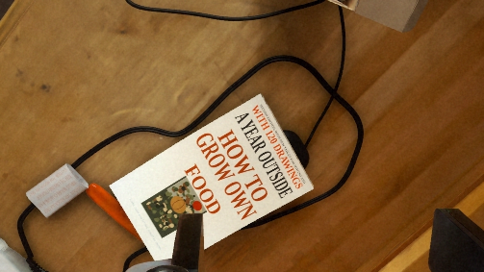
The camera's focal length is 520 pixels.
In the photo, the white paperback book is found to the left of the gripper.
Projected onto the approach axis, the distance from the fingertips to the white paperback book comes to 0.33 metres.
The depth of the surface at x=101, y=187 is 0.53 metres.
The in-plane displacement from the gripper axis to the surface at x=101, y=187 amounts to 0.15 metres left and 0.11 metres down.
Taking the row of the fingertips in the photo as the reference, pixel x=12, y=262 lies below it.
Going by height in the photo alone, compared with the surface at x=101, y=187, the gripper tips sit lower.
